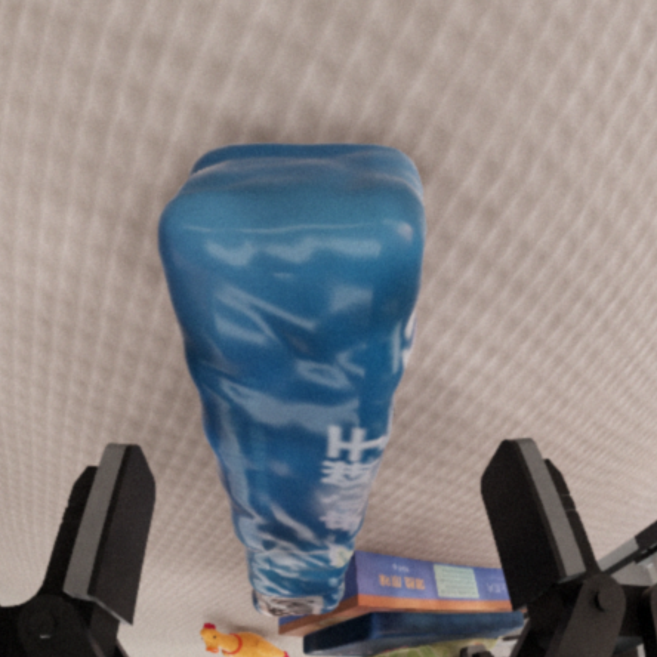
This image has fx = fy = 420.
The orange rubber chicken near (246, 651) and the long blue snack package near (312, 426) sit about 39.9 centimetres from each other.
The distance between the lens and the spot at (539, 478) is 8.0 centimetres.
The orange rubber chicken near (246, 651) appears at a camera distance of 33.0 centimetres.
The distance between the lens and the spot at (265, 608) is 17.3 centimetres.
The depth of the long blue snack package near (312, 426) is 8.7 centimetres.
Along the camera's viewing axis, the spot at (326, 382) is 8.0 centimetres out.
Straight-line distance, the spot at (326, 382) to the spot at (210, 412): 2.6 centimetres.
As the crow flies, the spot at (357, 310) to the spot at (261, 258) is 1.8 centimetres.
